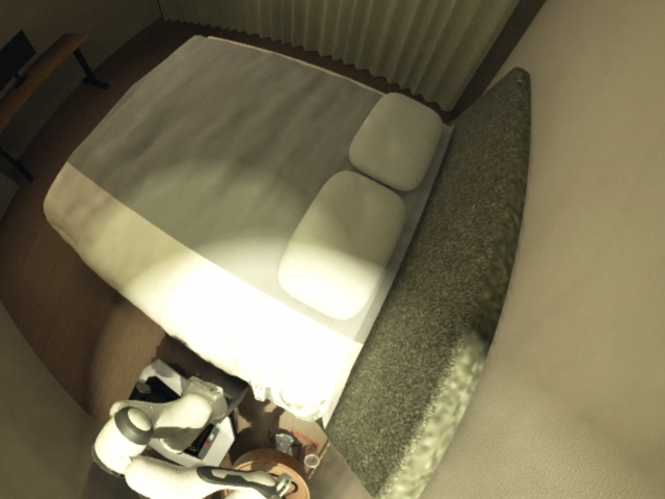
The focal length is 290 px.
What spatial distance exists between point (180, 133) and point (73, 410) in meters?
2.052

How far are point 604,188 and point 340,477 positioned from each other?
144.6 cm

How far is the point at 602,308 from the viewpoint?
14.19 inches

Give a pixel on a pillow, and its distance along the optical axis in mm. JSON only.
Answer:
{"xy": [318, 262], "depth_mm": 1141}

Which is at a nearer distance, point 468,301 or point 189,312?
point 468,301

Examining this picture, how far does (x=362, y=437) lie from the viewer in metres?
0.776

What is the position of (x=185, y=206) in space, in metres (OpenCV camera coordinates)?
(-0.721, -0.211, 1.283)

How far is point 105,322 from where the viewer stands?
5.121ft

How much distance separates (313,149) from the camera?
4.822ft

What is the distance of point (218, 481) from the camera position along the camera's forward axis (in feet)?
1.660

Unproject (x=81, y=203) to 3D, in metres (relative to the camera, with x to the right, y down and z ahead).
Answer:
(-1.470, -0.271, 1.230)

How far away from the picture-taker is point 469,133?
52.77 inches

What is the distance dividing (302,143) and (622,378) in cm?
154.8

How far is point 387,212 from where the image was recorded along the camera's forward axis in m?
1.244

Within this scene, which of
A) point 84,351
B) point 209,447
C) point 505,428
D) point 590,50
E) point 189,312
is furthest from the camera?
point 84,351

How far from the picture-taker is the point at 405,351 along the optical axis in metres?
0.871

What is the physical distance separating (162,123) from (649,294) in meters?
2.107

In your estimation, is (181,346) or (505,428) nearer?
(505,428)
